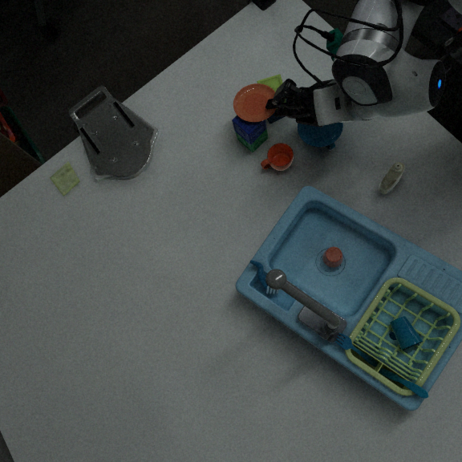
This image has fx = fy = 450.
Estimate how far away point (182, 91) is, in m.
1.18
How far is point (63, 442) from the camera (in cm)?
101.1
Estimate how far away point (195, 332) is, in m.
1.01
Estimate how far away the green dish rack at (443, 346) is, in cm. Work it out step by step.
Physical span: about 18.3 cm
Edge pixels: (374, 378), (429, 293)
Span in the image = sqrt((429 - 374)^2 + (378 - 293)^2) = 101 px
Depth = focal length * physical span / span in the image = 450 * 18.3 / 101 = 81.5 cm
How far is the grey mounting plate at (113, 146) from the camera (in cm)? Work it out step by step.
Physical span: about 17.4 cm
Edge pixels: (89, 162), (131, 110)
Span in the image = sqrt((131 - 89)^2 + (162 - 110)^2) = 67 px
Depth = focal length * physical span / span in the image = 450 * 17.4 / 67 = 116.9 cm
